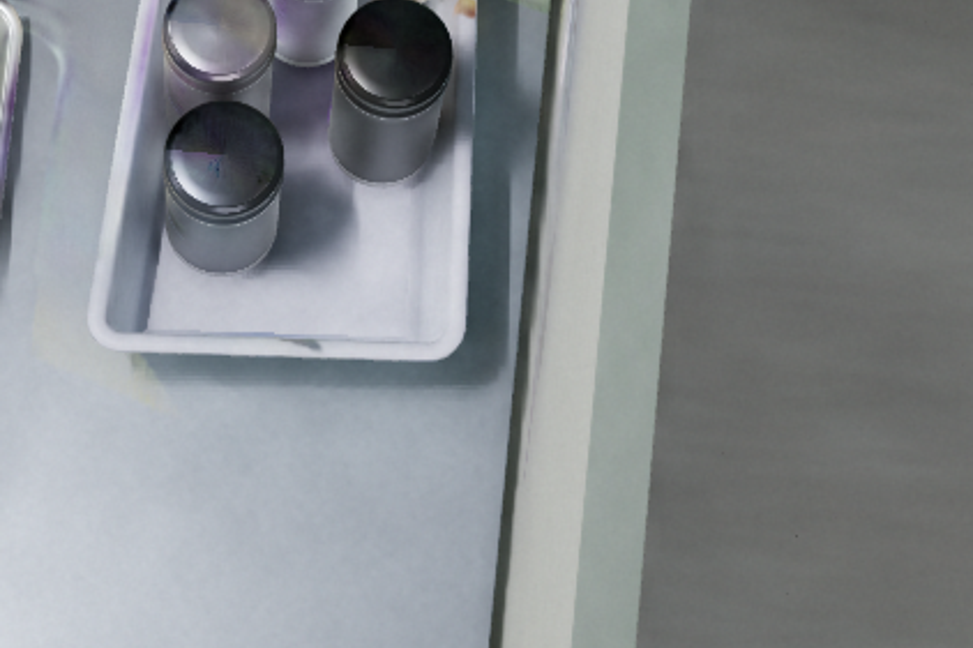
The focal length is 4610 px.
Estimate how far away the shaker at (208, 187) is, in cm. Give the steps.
True span ≈ 6.8 cm
Opposite edges: (166, 187), (280, 187)
Span in pixels = 280 - 166 = 114 px
Depth = focal length · true span / span in pixels = 4610 · 6.8 / 114 = 275.0 cm
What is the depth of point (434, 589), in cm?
288.0
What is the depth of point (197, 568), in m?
2.862
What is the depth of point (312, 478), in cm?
288.7
